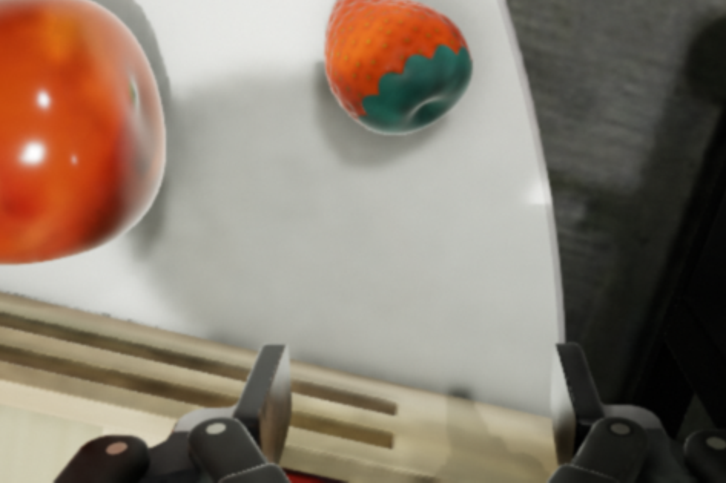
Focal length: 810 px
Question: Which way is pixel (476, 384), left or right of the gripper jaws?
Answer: Pretty sure it's right.

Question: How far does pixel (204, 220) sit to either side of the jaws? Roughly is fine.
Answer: It comes to 8 centimeters left.

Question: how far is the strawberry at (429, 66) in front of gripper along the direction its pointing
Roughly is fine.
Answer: Estimated 3 centimeters.

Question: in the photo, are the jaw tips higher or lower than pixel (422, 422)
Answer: In the photo, the jaw tips appear higher than pixel (422, 422).

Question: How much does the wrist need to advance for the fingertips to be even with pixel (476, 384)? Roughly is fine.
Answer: Around 7 centimeters forward.

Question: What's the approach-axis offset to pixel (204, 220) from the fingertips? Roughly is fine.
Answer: About 7 centimeters, forward only.

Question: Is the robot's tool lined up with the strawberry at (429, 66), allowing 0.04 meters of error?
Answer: No

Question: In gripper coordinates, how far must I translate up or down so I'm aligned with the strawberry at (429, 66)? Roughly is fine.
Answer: You'd move 8 centimeters up.

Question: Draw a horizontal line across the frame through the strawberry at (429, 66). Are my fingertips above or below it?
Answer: The fingertips appear below the strawberry at (429, 66) in the frame.

